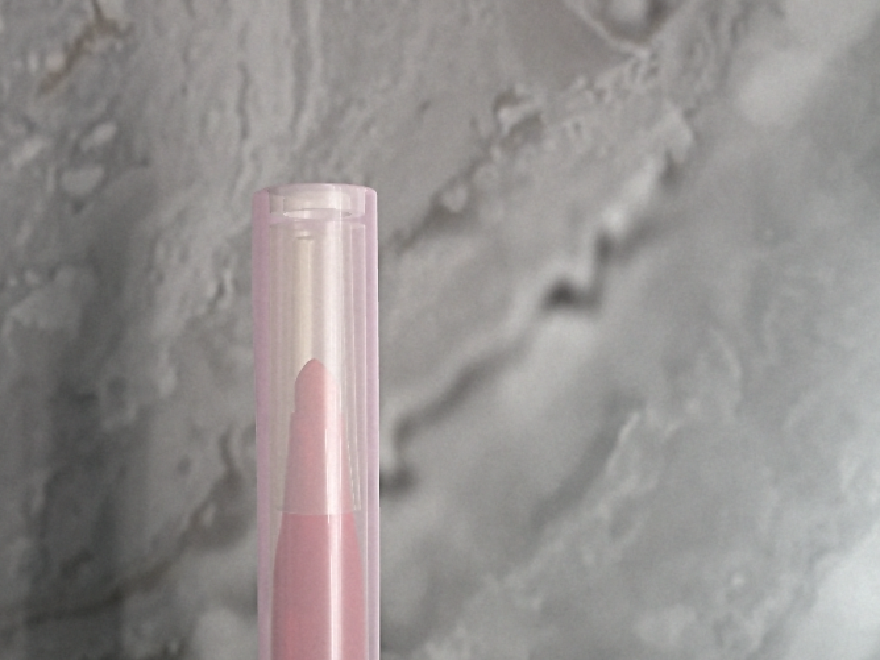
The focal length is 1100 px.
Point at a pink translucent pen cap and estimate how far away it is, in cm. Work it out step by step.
Position in the image: (324, 241)
Opposite edges: (255, 437), (379, 436)
Apparent size = √((379 − 255)² + (437 − 436)²) = 124 px
Physical size ≈ 1.0 cm
Distance = focal length × physical size / apparent size = 1100 × 1.0 / 124 = 8.9 cm
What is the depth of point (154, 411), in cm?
13.7
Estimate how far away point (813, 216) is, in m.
0.138
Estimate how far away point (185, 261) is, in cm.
13.7
